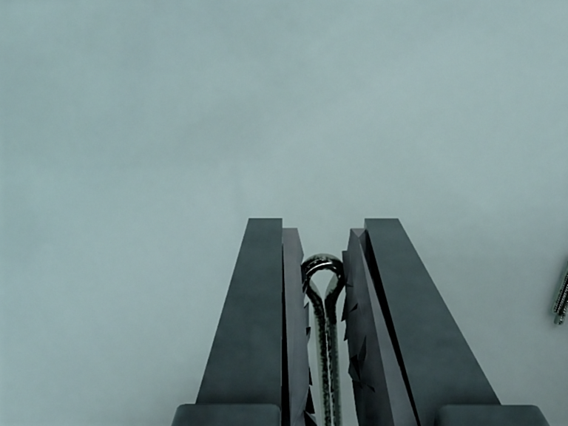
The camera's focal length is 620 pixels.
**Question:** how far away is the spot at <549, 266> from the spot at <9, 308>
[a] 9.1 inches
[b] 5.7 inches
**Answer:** [b]

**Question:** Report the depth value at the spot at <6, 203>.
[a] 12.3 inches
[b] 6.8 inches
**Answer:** [b]

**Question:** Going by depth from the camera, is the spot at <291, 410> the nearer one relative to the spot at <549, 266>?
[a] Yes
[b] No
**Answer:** [a]

